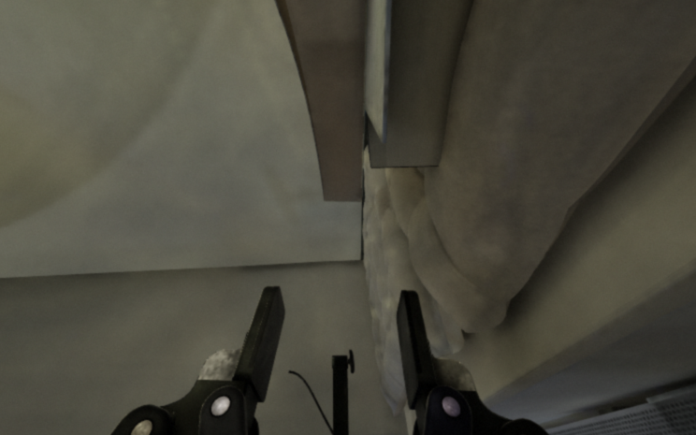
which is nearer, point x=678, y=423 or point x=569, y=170 point x=569, y=170
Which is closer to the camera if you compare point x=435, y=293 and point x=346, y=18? point x=346, y=18
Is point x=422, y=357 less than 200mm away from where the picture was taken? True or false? true
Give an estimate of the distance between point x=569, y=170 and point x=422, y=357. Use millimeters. 85mm
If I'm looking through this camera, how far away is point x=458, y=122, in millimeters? 114mm
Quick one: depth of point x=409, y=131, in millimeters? 129mm
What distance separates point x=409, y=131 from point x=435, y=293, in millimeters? 138mm
